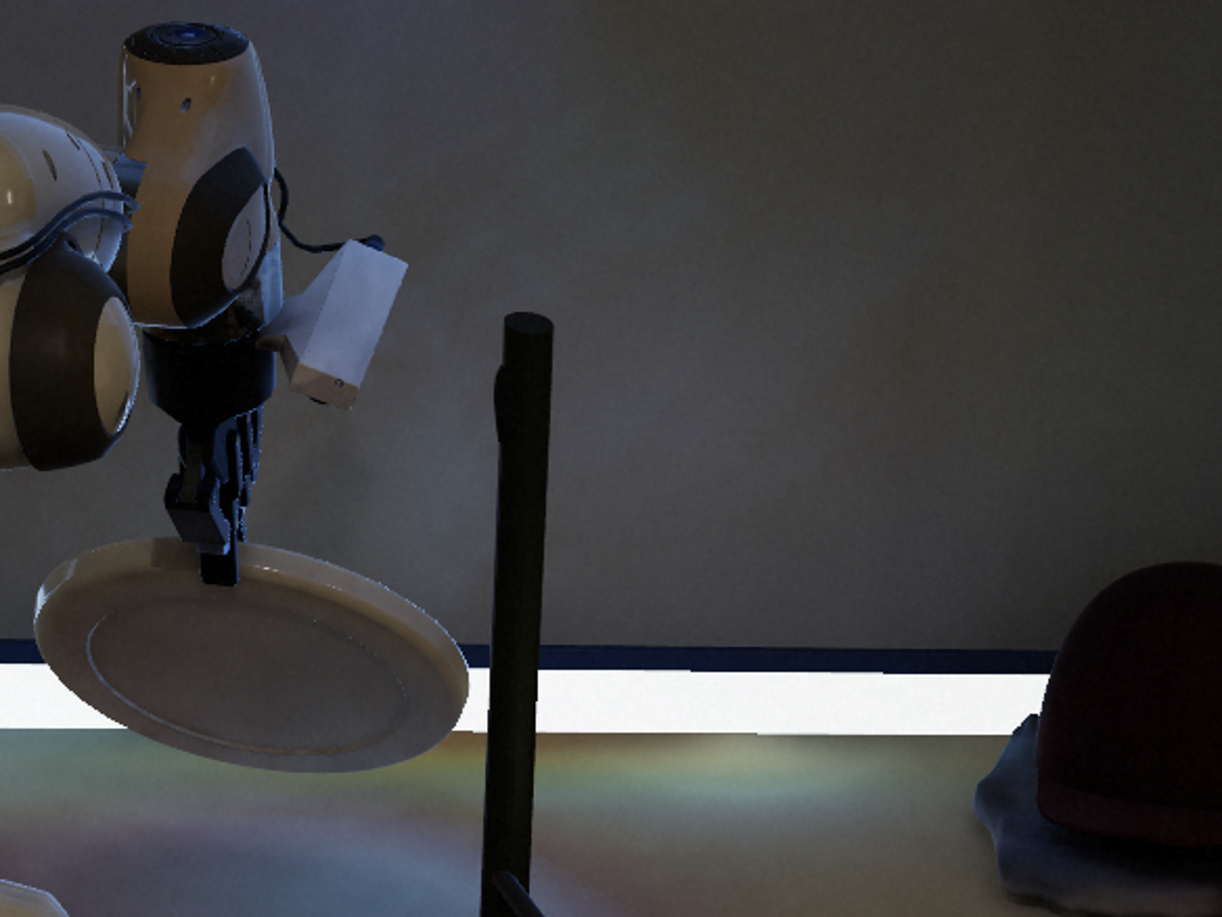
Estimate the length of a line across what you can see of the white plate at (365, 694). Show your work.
True span ≈ 26.1 cm
Opposite edges: (35, 612), (468, 698)
Span in pixels = √((468 - 35)² + (698 - 612)²) = 441 px
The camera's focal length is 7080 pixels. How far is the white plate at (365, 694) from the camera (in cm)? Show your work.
Depth = focal length × true span / span in pixels = 7080 × 26.1 / 441 = 419.0 cm
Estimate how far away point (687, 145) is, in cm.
437.4
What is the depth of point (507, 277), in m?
4.410
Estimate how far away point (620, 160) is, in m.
4.378
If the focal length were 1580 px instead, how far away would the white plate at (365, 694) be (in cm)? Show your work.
Depth = focal length × true span / span in pixels = 1580 × 26.1 / 441 = 93.5 cm
